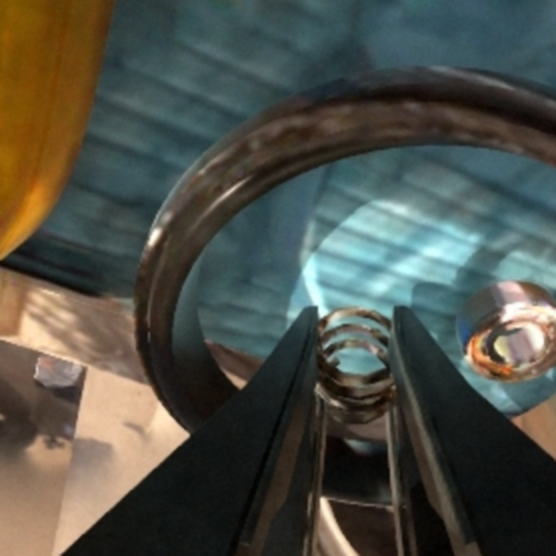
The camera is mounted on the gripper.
Is the camera closer to the small steel bearing located at [535, 315] than to the small metal spring located at [331, 387]? (yes/no)

no

The small metal spring located at [331, 387] from the black ring located at [341, 129], distance? In centimetres, please. Tell me briefly.

5.2 cm or so.

The black ring located at [341, 129] vs the spot at [297, 191], which is nearer the lens? Answer in a sentence.

The black ring located at [341, 129] sits closer.

depth of the spot at [521, 353]
In centimetres, please. Tell me briefly.

12.6 cm or so.

distance from the spot at [103, 233] to the small steel bearing located at [535, 315]? In centimetres, please. Tell me briefly.

About 12.9 cm apart.

